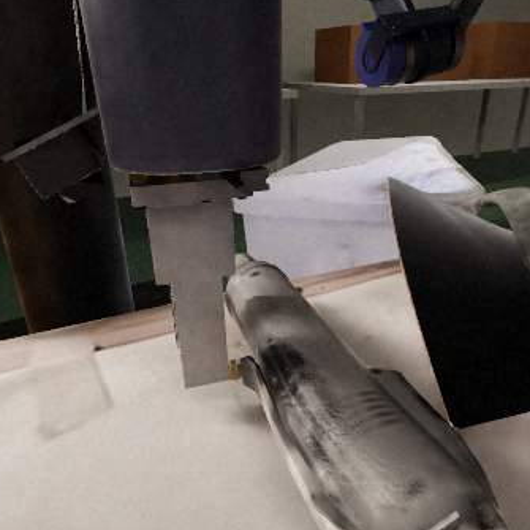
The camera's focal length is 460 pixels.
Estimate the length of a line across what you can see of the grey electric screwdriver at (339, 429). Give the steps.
Actual size ≈ 5.1 cm
Edges: (283, 458), (417, 391)
Size in the image = √((417 − 283)² + (458 − 391)²) = 150 px
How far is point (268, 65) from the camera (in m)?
0.104
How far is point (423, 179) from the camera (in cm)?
90.5
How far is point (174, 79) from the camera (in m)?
0.095
